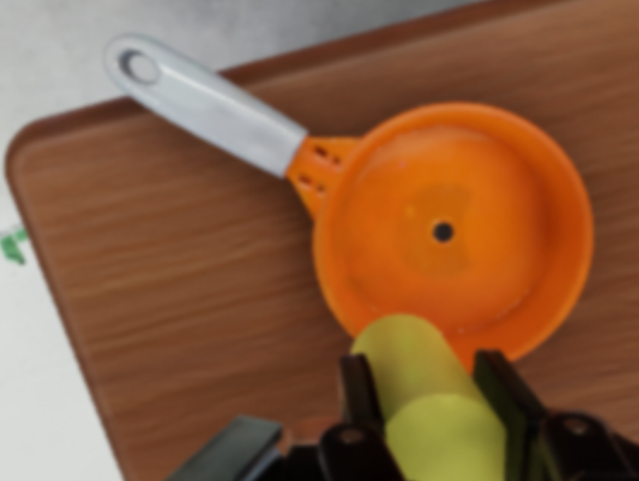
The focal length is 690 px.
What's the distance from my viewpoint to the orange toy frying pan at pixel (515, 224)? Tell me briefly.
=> The orange toy frying pan at pixel (515, 224) sits about 0.244 meters away.
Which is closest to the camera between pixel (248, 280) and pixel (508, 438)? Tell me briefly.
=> Pixel (508, 438), by the look of it.
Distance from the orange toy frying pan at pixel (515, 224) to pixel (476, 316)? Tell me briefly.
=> Estimated: 0.036 meters.
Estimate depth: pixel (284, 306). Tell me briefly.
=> 0.258 meters from the camera.
